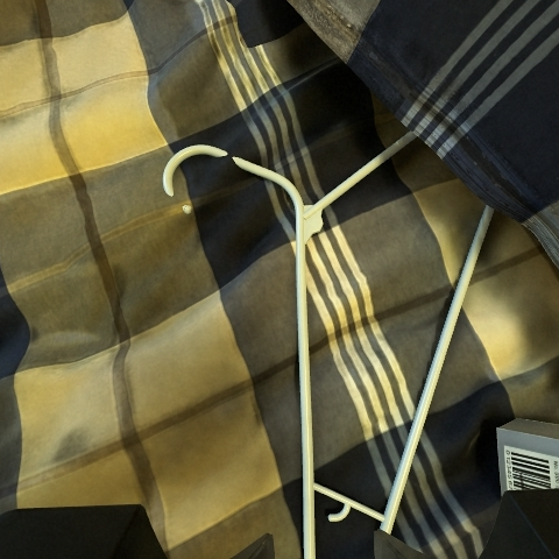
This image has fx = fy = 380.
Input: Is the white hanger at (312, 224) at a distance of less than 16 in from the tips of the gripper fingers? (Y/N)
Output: Y
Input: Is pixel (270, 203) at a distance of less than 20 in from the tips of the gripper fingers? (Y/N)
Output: Y
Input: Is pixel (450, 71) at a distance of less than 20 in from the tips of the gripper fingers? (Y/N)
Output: Y
